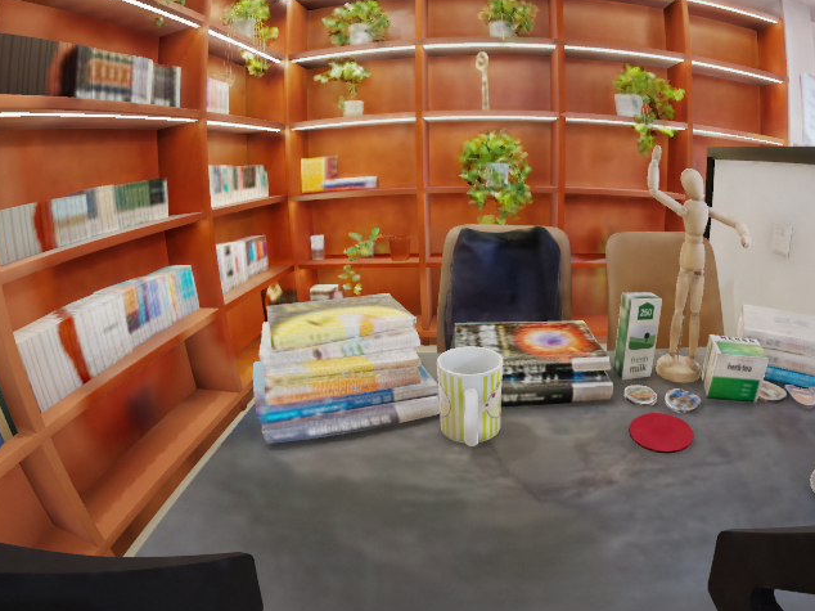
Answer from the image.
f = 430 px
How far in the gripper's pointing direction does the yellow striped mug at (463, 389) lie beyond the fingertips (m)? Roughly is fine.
Approximately 0.41 m.
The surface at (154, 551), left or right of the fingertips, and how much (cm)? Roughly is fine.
Maybe 31 cm left.
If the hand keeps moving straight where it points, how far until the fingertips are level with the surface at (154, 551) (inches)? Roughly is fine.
Something like 9 in.
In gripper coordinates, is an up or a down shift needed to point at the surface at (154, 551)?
The gripper should go down.
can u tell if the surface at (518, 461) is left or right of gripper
Right, that's it.
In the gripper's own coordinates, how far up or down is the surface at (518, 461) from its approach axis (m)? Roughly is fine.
It's 0.10 m down in the gripper's frame.
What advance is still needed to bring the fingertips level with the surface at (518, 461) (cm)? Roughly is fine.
That'd be 41 cm.
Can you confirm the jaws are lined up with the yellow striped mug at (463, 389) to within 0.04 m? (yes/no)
Yes
